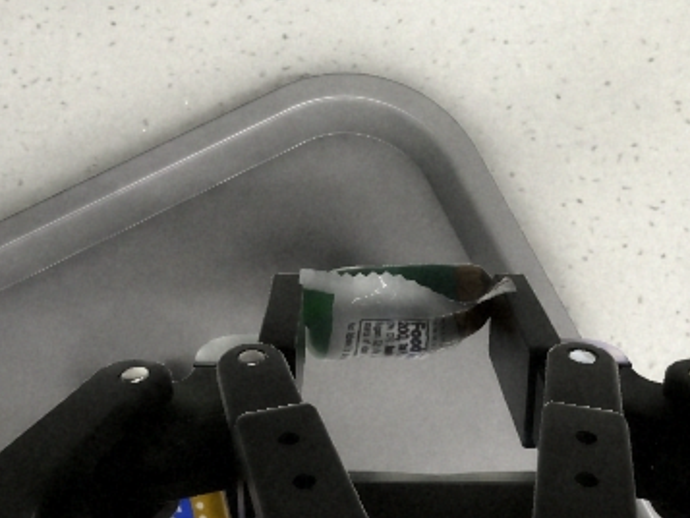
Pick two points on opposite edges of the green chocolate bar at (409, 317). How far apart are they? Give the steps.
Physical size ≈ 2.2 cm
Endpoints: (407, 264), (412, 359)
Size in pixels = √((412 - 407)² + (359 - 264)²) = 95 px
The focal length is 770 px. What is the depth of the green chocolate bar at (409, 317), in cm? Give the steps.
Depth = focal length · physical size / size in pixels = 770 · 2.2 / 95 = 17.8 cm
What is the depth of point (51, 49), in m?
0.324
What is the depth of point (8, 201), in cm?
31.0
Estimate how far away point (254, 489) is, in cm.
9.7
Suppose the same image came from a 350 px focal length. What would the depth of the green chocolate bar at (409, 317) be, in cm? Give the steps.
Depth = focal length · physical size / size in pixels = 350 · 2.2 / 95 = 8.1 cm
